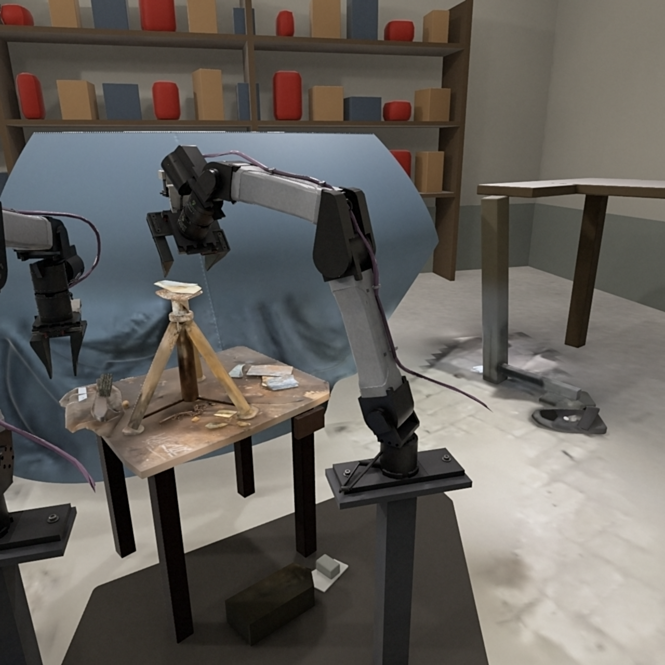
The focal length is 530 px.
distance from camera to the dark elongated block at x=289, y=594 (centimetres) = 117.2
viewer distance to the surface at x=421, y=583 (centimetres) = 127.6
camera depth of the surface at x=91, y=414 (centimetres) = 111.9
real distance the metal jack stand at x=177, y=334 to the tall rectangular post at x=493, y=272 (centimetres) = 149.2
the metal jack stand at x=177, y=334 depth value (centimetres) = 109.5
